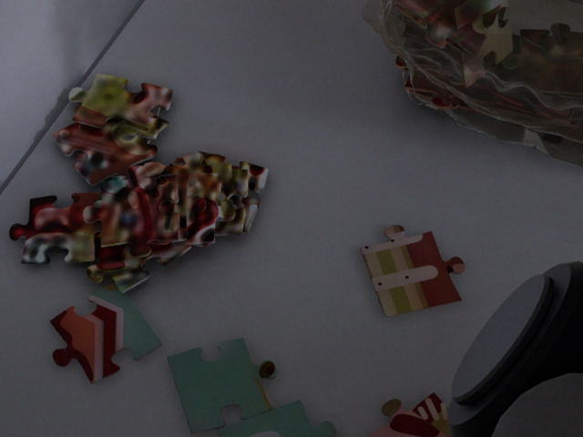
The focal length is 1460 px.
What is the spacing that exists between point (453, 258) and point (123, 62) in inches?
10.42

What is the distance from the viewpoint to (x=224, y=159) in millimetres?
905

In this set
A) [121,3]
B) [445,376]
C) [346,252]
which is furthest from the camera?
[121,3]

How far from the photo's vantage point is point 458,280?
854 mm

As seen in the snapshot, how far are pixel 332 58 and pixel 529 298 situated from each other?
0.561 m

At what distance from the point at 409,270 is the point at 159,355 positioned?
15.4 cm

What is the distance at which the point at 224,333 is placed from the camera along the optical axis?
32.80 inches

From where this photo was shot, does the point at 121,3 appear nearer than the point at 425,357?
No

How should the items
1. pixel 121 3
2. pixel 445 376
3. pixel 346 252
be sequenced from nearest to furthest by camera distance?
pixel 445 376
pixel 346 252
pixel 121 3

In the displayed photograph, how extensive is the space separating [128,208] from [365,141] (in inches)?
6.33

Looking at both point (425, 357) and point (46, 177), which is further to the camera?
point (46, 177)

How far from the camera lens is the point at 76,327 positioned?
0.834m

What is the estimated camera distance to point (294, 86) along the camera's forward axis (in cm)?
95.0

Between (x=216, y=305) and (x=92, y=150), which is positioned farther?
(x=92, y=150)

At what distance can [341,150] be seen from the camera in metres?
0.916

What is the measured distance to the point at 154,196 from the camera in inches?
34.15

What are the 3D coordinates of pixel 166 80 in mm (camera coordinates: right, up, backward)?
(-82, 91, -955)

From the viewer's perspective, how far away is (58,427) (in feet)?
2.614

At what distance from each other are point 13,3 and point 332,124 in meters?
0.217

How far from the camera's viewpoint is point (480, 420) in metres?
0.406

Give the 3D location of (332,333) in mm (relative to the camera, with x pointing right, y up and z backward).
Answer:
(24, -66, -832)

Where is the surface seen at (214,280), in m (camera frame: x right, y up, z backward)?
(-0.045, -0.037, -0.856)

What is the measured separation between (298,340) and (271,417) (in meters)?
0.054
